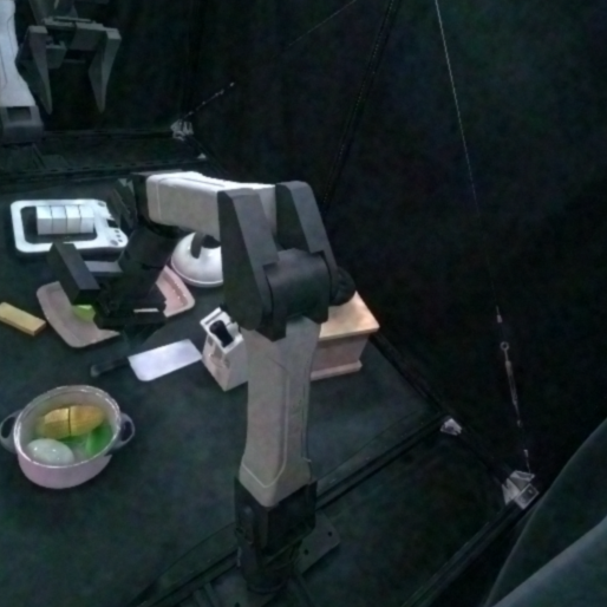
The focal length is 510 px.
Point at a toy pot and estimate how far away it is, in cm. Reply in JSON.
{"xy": [59, 397], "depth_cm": 66.0}
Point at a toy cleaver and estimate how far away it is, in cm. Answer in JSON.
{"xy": [173, 361], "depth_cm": 80.8}
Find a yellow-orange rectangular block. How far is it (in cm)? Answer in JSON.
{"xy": [11, 314], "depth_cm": 77.7}
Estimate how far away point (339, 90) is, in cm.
97.2
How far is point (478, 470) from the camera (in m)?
0.830
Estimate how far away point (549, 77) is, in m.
0.683
